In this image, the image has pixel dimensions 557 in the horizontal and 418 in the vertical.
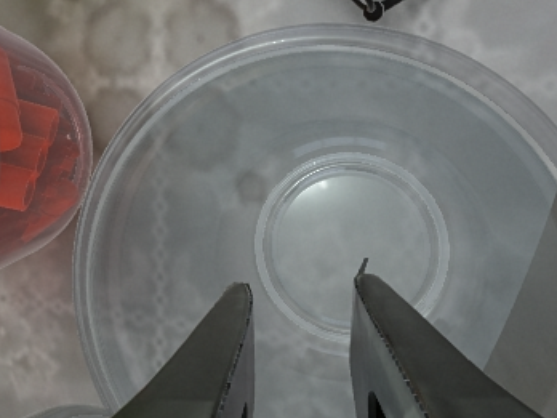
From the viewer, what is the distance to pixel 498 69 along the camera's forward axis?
17.5 cm

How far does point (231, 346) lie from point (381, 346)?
0.059 ft

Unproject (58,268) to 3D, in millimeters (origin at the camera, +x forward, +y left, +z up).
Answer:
(241, 115, -31)

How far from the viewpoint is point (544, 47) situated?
0.558ft

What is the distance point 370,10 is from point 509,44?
0.058 meters

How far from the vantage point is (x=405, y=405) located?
46 mm

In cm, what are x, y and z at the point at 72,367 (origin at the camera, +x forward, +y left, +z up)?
(24.6, 11.0, -8.5)

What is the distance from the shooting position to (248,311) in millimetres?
66

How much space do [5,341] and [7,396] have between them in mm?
32

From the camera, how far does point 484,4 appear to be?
174 mm

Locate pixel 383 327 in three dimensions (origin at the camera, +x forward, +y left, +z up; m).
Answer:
(0.056, -0.013, -0.015)

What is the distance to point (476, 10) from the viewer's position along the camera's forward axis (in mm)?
175

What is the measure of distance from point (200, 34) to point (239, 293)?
166 mm

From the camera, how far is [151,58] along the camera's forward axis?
8.41 inches

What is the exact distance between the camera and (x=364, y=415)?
6.7 cm

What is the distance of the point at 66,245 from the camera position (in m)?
0.238
